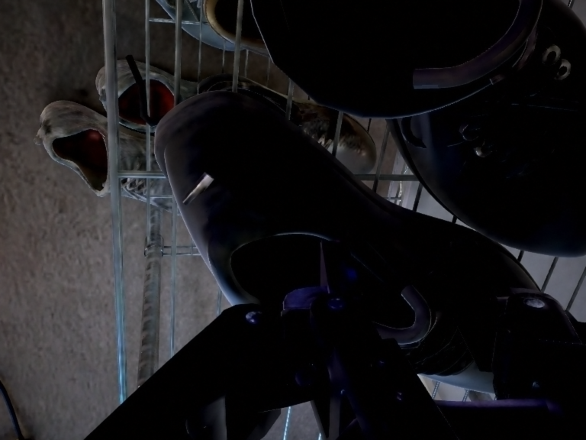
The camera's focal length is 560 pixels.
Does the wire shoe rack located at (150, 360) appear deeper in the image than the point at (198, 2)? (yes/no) no
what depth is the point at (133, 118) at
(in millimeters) Around 830mm.
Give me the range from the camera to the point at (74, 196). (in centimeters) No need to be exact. 93cm or so.
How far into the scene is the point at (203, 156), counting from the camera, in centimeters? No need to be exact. 25cm from the camera.
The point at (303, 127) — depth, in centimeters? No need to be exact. The depth is 67cm.
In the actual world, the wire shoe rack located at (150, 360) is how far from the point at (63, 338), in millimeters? Close to 526mm.
